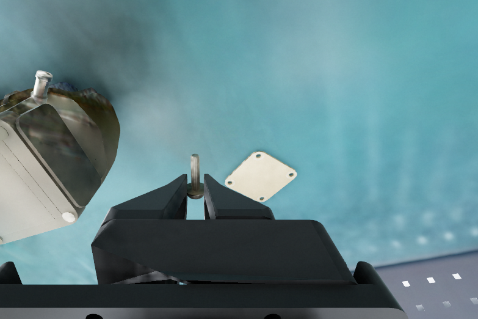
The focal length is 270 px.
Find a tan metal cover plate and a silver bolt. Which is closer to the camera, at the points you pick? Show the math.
Tan metal cover plate: at (255, 172), depth ~ 33.0 cm
Silver bolt: at (194, 189), depth ~ 15.8 cm
Depths: 15.8 < 33.0
Closer to the camera: silver bolt
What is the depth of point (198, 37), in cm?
23.4
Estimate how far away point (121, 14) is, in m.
0.222
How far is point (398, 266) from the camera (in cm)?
47.3
